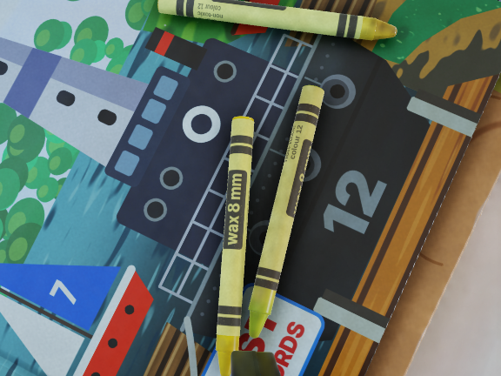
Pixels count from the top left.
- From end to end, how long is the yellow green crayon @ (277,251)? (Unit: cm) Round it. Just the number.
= 9
